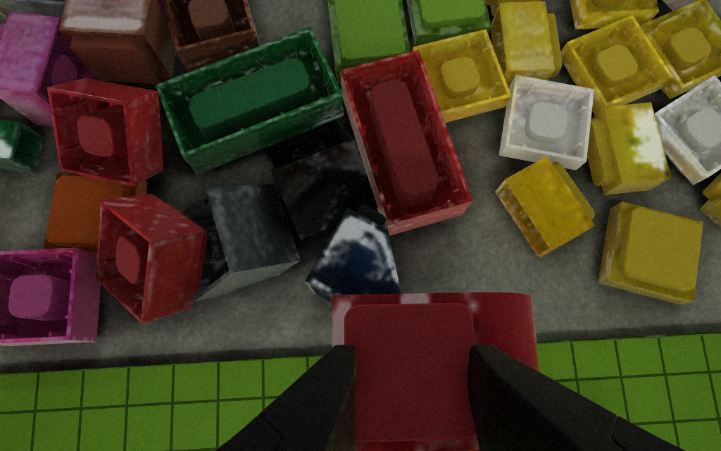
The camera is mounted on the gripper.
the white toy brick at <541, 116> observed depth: 212 millimeters
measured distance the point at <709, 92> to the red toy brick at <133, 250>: 233 millimeters
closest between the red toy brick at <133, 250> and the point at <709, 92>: the red toy brick at <133, 250>
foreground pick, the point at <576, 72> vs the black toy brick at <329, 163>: the black toy brick at <329, 163>
